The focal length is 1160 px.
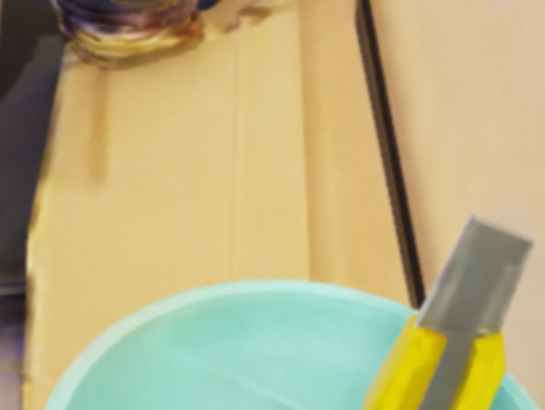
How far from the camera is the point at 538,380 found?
0.255m

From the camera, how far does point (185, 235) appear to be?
34.9 cm

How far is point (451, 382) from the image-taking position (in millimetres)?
192

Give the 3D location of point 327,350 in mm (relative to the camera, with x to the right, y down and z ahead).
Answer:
(10, 27, 217)

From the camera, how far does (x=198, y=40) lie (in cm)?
42.5

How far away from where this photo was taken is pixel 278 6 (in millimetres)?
446

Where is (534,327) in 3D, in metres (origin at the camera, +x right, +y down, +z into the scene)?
(0.059, 0.027, 0.259)

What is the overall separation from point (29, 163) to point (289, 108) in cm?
9.0

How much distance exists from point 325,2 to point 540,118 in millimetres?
212

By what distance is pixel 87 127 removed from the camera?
0.383 meters

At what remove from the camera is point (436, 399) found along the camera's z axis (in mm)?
194

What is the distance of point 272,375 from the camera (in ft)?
0.721

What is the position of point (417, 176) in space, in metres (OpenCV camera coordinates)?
(0.048, -0.009, 0.384)

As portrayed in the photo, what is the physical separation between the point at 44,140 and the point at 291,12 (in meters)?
0.111

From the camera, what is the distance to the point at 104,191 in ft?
1.181
